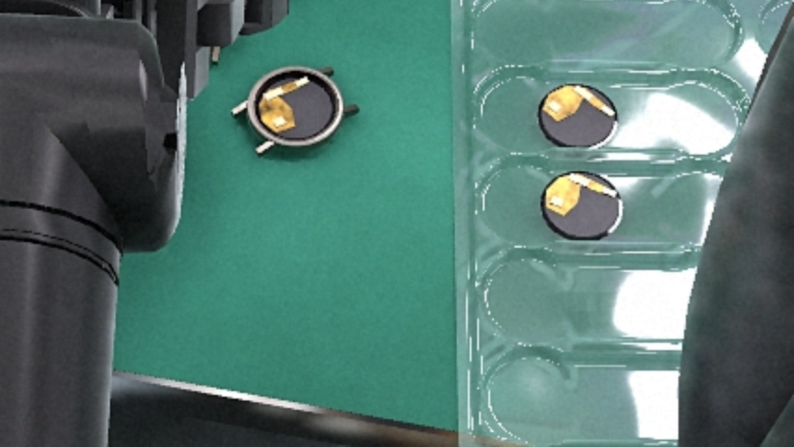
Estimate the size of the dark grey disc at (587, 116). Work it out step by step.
Physical size ≈ 3.6 cm
Edge pixels: (537, 113), (616, 118)
Size in the image = √((616 − 537)² + (118 − 113)²) = 79 px
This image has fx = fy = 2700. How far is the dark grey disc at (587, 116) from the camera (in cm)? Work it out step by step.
Distance from the camera = focal length × physical size ÷ size in the image = 2700 × 3.6 ÷ 79 = 123.0 cm
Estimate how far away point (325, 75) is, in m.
1.241
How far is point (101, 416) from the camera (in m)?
0.821
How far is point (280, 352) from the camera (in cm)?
116.4
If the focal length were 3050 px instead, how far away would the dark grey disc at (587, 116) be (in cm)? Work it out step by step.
Distance from the camera = focal length × physical size ÷ size in the image = 3050 × 3.6 ÷ 79 = 139.0 cm
